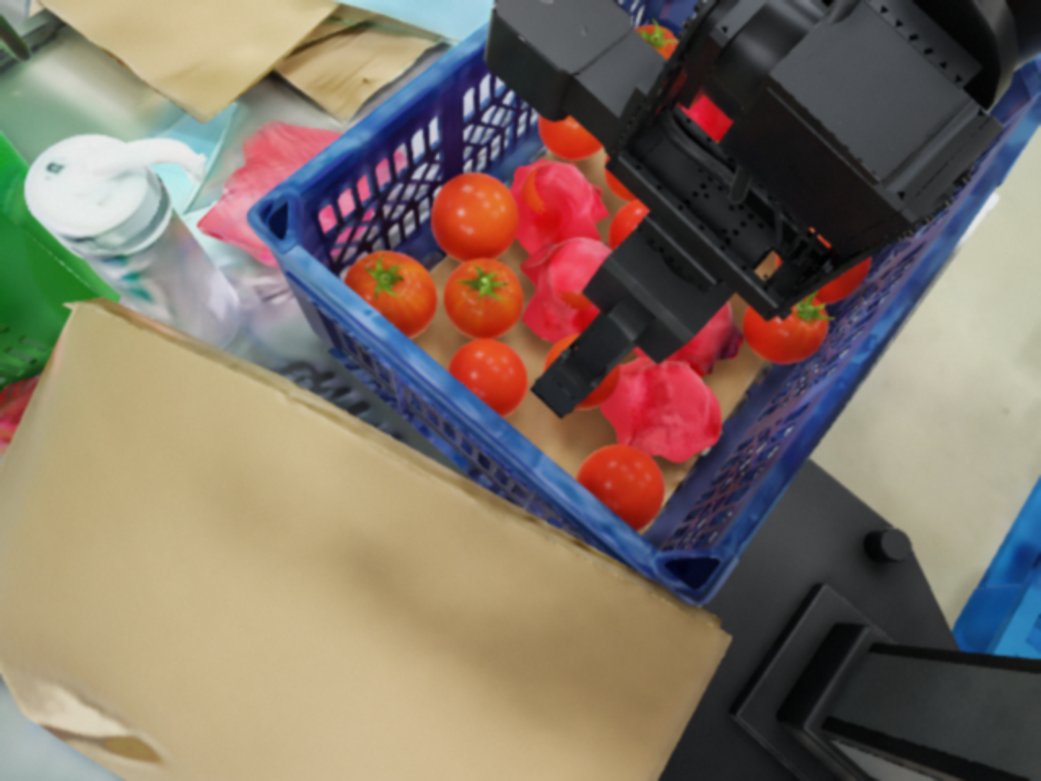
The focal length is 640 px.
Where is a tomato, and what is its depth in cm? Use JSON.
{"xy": [461, 209], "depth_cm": 49.1}
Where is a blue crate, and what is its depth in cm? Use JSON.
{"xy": [290, 218], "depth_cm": 37.9}
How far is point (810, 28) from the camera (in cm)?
19.3
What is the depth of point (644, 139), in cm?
27.6
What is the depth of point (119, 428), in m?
0.385
